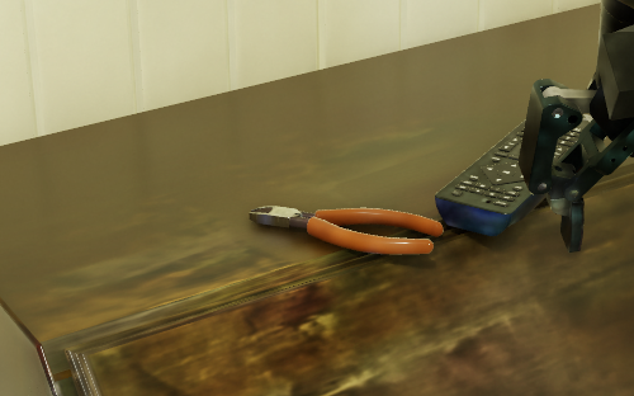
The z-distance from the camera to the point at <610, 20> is 78 centimetres.
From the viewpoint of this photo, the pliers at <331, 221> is 97 centimetres away.
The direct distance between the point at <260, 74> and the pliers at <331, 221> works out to 28 centimetres.
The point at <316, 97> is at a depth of 117 centimetres.
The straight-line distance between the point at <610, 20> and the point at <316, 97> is 42 centimetres.
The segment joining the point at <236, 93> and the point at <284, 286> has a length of 30 centimetres.
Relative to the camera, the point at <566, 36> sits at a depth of 129 centimetres.
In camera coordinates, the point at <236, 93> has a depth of 118 centimetres.
